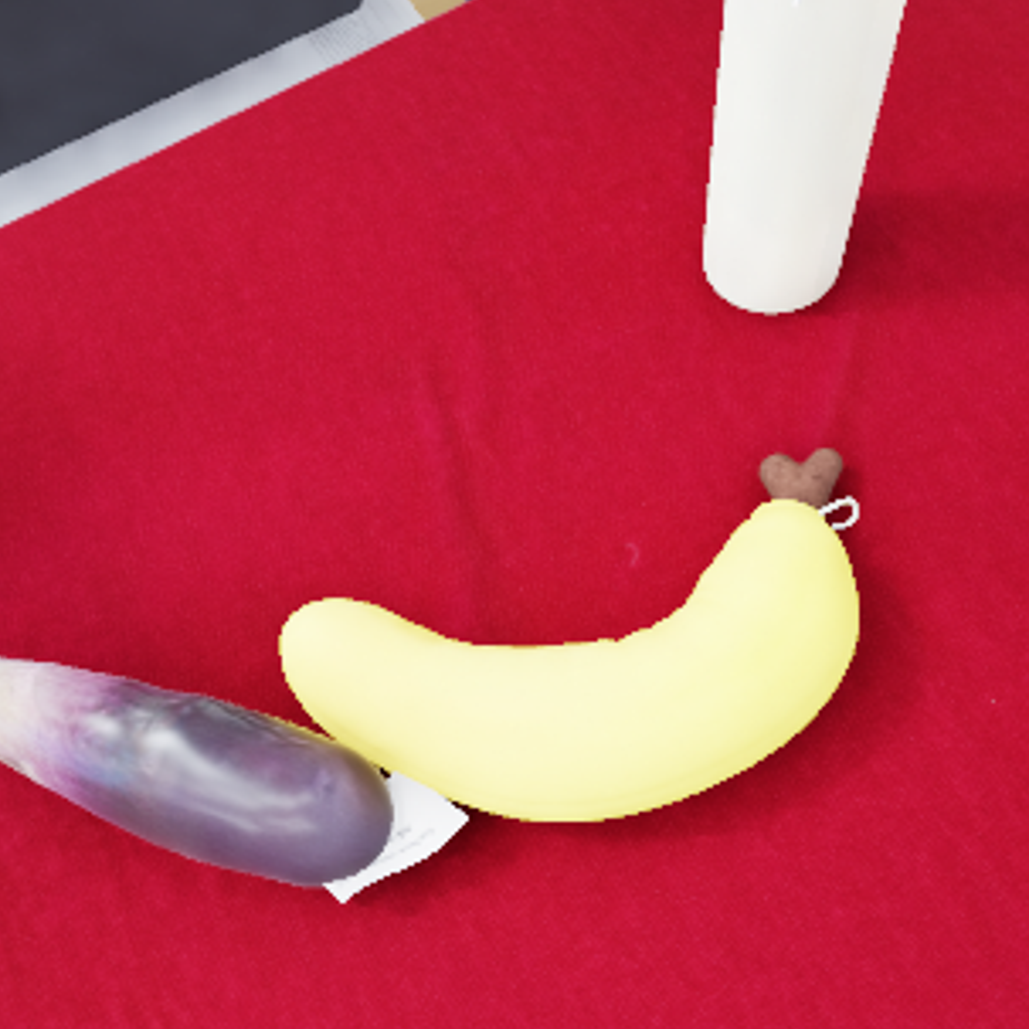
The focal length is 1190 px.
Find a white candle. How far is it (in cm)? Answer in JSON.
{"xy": [796, 113], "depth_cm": 34.3}
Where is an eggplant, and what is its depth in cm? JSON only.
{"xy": [219, 782], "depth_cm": 32.6}
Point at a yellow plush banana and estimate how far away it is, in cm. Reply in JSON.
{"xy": [399, 687], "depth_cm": 33.5}
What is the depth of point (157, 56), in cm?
71.7
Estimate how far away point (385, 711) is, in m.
0.335
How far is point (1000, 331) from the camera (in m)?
0.415
